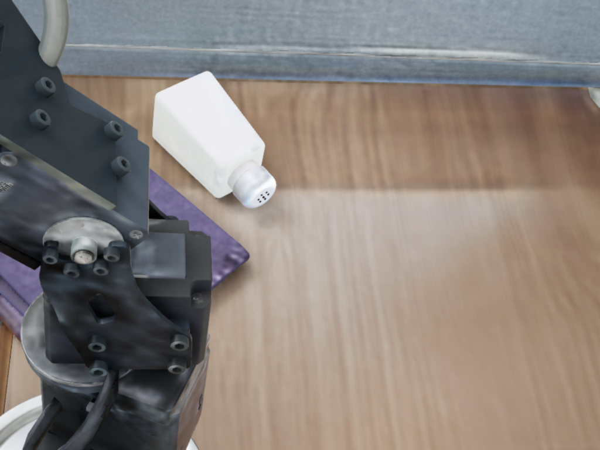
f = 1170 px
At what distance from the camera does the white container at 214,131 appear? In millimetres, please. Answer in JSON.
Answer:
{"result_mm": 603}
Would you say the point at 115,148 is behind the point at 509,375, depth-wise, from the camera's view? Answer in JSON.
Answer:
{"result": false}
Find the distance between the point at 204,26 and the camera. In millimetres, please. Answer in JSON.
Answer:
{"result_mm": 654}
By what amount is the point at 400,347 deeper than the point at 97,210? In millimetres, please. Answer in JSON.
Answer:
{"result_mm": 275}
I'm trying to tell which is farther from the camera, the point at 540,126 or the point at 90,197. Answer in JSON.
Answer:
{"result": "point at 540,126"}
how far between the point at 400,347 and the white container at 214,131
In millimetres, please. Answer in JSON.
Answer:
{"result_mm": 146}
